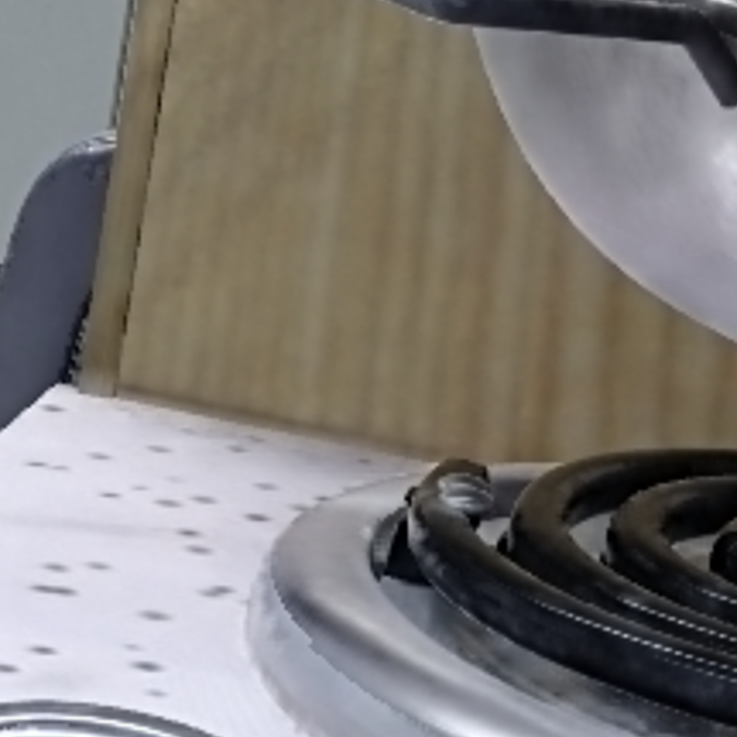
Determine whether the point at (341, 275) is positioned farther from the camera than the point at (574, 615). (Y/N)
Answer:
Y
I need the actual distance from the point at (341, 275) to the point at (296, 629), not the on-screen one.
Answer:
10.9 centimetres
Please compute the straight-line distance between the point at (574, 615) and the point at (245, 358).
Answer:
12.9 centimetres
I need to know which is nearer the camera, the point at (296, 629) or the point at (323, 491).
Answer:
The point at (296, 629)
